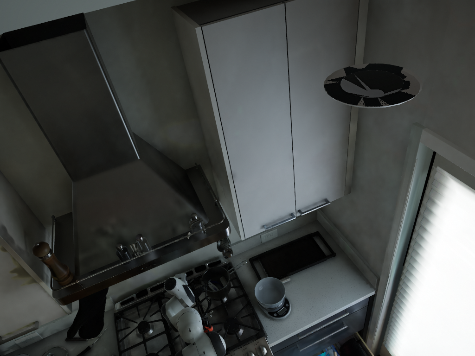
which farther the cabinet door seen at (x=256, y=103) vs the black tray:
The black tray.
